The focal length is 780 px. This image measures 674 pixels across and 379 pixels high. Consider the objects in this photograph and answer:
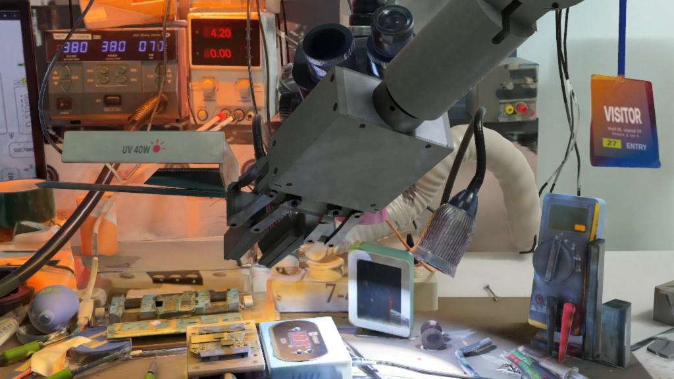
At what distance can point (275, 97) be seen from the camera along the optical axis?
1.248 m

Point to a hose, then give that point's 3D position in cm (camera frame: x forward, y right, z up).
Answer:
(45,251), at (95.2, -35.5, -7.5)

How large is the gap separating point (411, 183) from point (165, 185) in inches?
16.09

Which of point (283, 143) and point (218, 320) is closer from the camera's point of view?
point (283, 143)

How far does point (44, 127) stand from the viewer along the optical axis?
3.148ft

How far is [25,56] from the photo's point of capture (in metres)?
1.133

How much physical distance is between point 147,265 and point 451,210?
18.98 inches

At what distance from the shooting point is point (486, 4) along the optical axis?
41.9 cm

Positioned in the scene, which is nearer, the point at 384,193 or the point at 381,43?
the point at 384,193

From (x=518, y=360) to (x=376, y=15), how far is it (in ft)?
1.284

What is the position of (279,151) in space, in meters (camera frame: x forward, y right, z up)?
(0.536, -0.040, 0.026)

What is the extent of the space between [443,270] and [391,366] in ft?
0.398

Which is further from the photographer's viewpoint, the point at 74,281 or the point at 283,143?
the point at 74,281

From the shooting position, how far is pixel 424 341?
867 millimetres

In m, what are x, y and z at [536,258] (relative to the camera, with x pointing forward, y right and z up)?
(0.864, 0.220, -0.076)

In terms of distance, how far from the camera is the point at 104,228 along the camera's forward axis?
1.101 metres

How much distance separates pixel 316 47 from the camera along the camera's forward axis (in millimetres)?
657

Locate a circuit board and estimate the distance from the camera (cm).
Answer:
(203, 343), 76.1 cm

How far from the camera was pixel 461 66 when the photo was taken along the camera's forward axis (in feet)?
1.441
